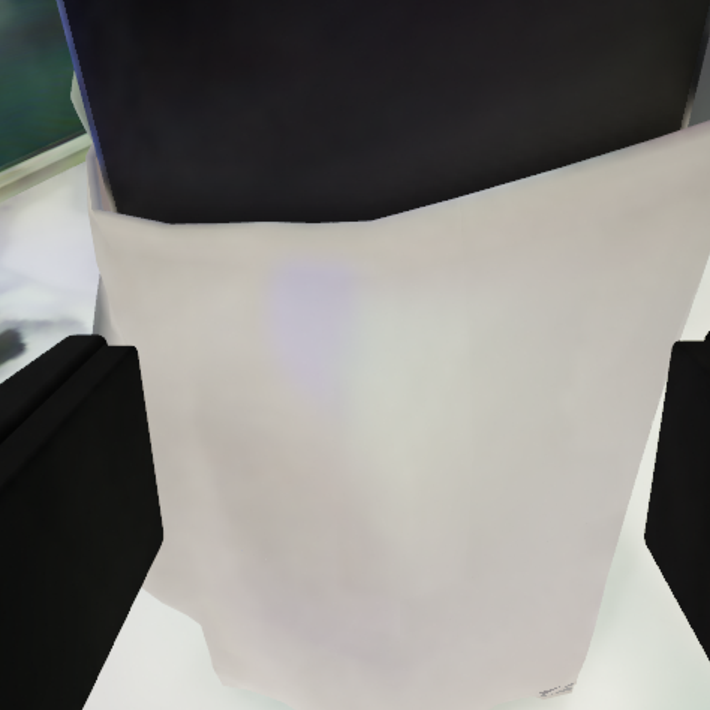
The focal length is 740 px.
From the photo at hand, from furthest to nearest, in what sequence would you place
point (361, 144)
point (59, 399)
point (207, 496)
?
point (207, 496)
point (361, 144)
point (59, 399)

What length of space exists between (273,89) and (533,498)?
0.061 metres

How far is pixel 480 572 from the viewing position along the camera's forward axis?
0.103m

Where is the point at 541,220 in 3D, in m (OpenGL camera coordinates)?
(0.019, 0.014, -0.076)

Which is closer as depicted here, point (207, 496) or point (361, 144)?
point (361, 144)

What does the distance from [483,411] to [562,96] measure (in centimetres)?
3.5

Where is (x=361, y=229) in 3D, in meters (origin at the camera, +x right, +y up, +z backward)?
(0.001, 0.013, -0.079)

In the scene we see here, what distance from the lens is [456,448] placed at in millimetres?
89

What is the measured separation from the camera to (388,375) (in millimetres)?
83

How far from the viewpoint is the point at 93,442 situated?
0.060 metres

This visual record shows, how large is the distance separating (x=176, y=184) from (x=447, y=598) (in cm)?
6.6

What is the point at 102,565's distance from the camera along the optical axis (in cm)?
6.2

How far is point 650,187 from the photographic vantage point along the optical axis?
2.92 inches

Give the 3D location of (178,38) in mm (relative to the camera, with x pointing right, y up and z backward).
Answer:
(-18, 32, -76)

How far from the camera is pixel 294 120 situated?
0.081 m

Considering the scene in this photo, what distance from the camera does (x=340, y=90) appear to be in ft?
0.258

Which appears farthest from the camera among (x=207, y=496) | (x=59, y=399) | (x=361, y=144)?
(x=207, y=496)

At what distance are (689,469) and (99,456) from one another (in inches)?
2.00

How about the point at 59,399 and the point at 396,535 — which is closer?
the point at 59,399

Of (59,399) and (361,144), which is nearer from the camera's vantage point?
(59,399)

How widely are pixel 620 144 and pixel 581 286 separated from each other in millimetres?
16

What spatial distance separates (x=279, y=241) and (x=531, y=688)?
10.3cm

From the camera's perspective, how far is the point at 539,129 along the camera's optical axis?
80 millimetres
